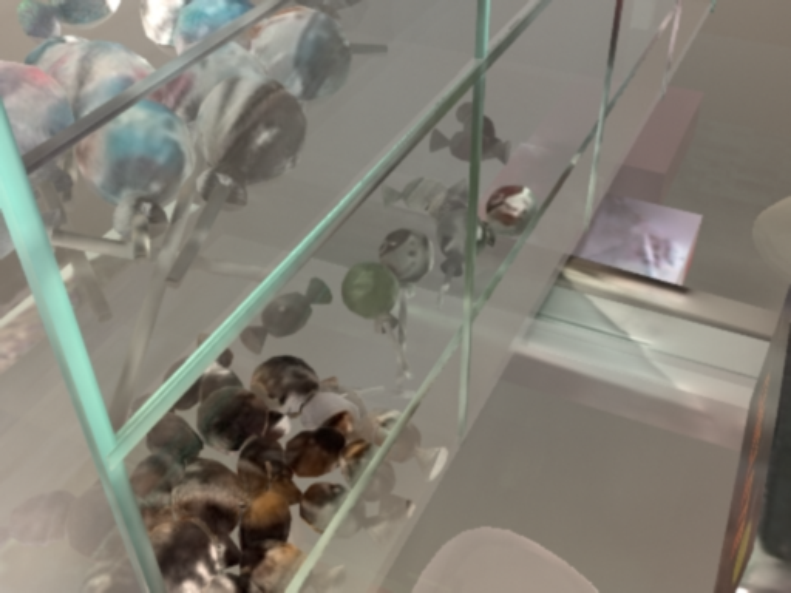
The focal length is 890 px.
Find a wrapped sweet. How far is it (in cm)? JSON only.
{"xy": [240, 420], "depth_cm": 31.1}
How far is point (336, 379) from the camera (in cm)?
34.0
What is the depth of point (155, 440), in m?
0.31
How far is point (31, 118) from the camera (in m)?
0.18
